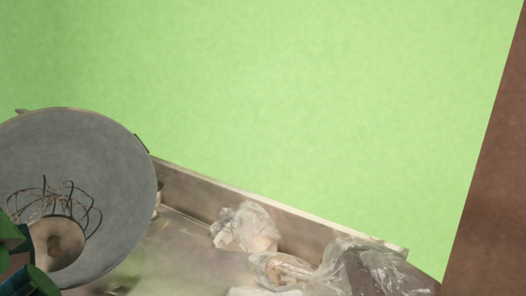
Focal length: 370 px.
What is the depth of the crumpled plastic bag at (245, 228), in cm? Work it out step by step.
Physical span ≈ 16.7 cm
Opposite edges: (212, 237), (269, 222)
Apparent span = √((269 − 212)² + (237 − 222)²) = 59 px
Distance from the camera = focal length × physical span ÷ apparent span = 370 × 16.7 ÷ 59 = 104.7 cm
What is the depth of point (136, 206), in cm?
87.7
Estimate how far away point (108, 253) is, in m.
0.823
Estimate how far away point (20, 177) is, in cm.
94.9
